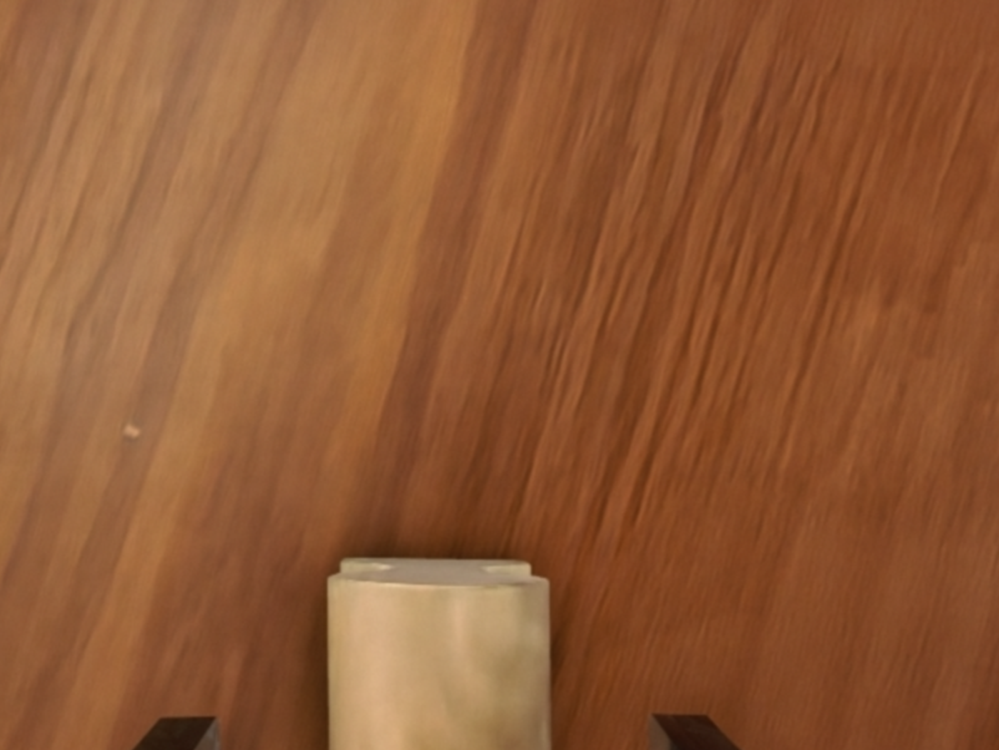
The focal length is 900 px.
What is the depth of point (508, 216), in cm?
15.3
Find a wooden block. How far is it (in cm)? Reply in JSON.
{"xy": [473, 653], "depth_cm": 12.1}
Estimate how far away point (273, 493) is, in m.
0.153
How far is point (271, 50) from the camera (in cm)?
15.4
